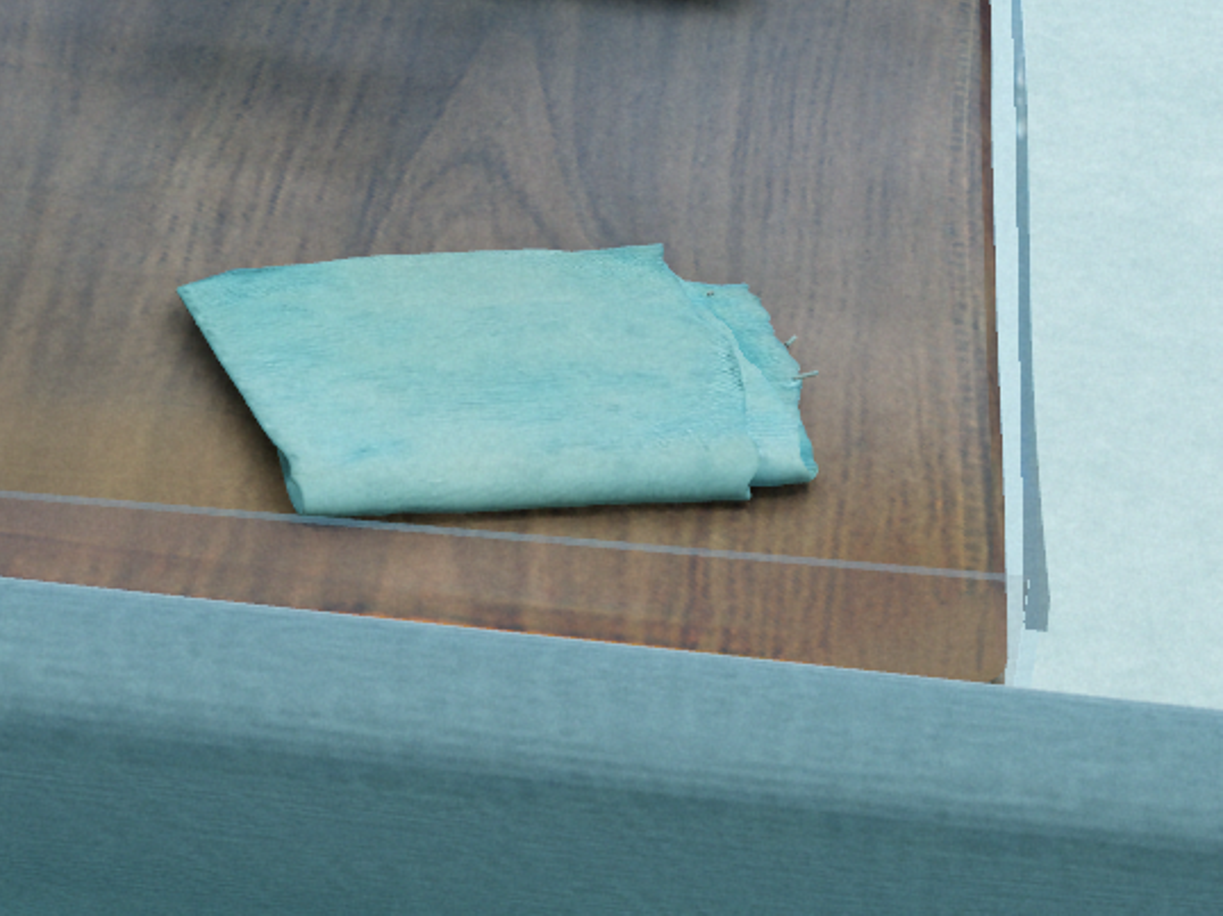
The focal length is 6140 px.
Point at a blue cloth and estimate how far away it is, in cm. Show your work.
Position in the image: (683, 405)
Edge pixels: (239, 392), (800, 366)
Size in the image = √((800 - 239)² + (392 - 366)²) = 562 px
Actual size ≈ 12.9 cm
Distance = focal length × actual size / size in the image = 6140 × 12.9 / 562 = 140.9 cm
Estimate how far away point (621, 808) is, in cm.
88.9
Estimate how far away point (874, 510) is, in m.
1.303
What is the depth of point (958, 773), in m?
0.886
